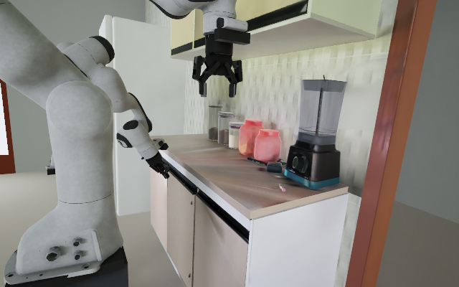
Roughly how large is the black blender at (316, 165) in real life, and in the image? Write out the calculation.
Physical size ≈ 20.4 cm
Edges: (286, 162), (339, 168)
Apparent size = sqrt((339 - 286)^2 + (168 - 162)^2) = 53 px
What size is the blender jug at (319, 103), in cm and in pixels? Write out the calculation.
Physical size ≈ 24.4 cm
Edges: (312, 144), (324, 77)
Apparent size = sqrt((324 - 312)^2 + (144 - 77)^2) = 68 px
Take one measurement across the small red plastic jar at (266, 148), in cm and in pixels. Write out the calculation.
Physical size ≈ 12.7 cm
Edges: (254, 147), (280, 150)
Apparent size = sqrt((280 - 254)^2 + (150 - 147)^2) = 26 px
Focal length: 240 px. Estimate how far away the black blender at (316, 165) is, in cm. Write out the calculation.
Depth = focal length * physical size / apparent size = 240 * 20.4 / 53 = 92.4 cm
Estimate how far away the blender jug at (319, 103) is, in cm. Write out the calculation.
Depth = focal length * physical size / apparent size = 240 * 24.4 / 68 = 86.1 cm
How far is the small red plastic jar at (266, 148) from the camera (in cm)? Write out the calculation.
Depth = focal length * physical size / apparent size = 240 * 12.7 / 26 = 117.2 cm
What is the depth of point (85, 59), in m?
0.838
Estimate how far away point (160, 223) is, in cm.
164.7
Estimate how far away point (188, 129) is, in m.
2.387
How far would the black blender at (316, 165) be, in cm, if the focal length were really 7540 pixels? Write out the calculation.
Depth = focal length * physical size / apparent size = 7540 * 20.4 / 53 = 2902.2 cm
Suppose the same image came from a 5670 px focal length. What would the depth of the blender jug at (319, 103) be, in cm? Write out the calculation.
Depth = focal length * physical size / apparent size = 5670 * 24.4 / 68 = 2034.5 cm
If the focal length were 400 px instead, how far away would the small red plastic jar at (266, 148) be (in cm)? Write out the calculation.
Depth = focal length * physical size / apparent size = 400 * 12.7 / 26 = 195.4 cm
